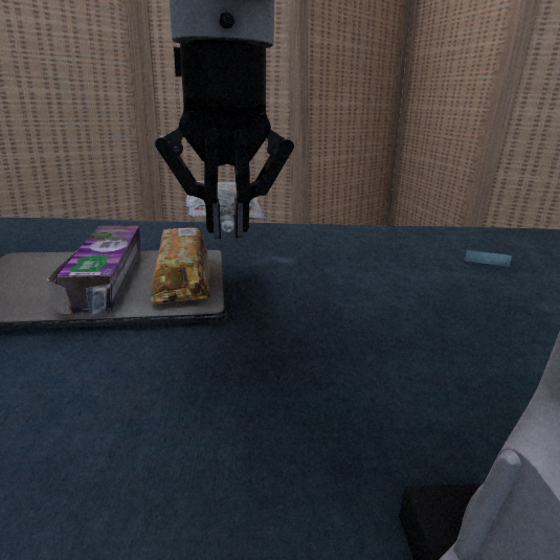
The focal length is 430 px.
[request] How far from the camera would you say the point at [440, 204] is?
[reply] 138.8 centimeters
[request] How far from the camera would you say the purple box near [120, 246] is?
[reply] 52.5 centimeters
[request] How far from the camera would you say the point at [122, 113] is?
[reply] 130.9 centimeters
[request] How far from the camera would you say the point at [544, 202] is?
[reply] 115.4 centimeters
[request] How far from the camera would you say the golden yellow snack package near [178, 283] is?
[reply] 48.1 centimeters
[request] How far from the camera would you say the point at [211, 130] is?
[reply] 38.5 centimeters
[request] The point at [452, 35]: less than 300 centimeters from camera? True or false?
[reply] True
